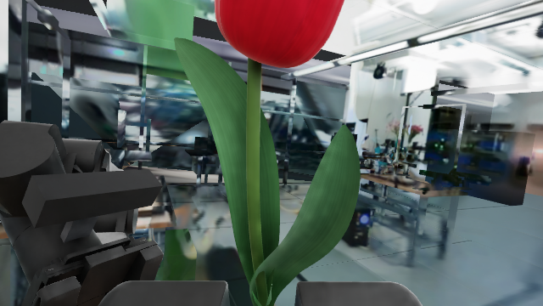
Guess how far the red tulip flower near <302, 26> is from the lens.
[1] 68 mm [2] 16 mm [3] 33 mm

1

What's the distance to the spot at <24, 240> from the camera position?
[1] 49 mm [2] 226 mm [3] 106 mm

2

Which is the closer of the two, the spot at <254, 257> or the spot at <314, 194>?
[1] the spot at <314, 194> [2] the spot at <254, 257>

1

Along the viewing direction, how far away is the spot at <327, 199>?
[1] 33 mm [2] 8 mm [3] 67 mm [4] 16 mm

3

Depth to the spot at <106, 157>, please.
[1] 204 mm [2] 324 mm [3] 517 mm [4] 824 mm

2

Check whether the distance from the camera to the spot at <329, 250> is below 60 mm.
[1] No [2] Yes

1

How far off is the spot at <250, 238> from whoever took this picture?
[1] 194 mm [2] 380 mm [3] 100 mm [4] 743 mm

3

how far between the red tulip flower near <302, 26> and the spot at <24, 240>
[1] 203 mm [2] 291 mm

2

